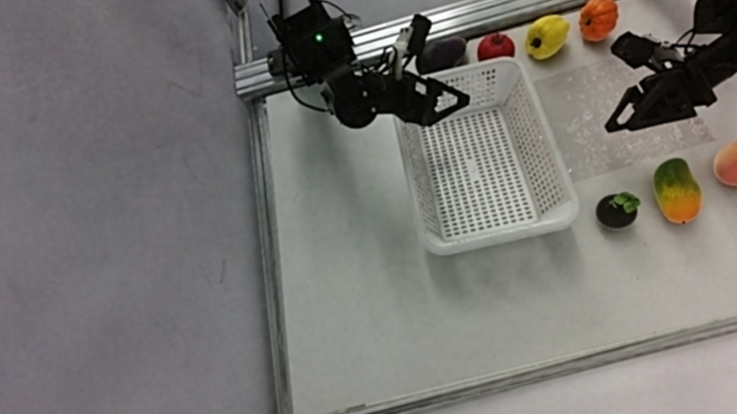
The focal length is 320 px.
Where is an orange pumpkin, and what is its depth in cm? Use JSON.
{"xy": [602, 21], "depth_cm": 67.2}
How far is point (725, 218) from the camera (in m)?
0.583
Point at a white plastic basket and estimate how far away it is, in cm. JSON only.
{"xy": [508, 73], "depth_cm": 63.6}
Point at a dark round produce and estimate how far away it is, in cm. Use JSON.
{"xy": [620, 209], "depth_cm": 55.0}
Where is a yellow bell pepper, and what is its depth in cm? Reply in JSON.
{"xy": [555, 31], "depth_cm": 66.7}
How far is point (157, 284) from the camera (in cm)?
41.2
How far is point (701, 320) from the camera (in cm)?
53.6
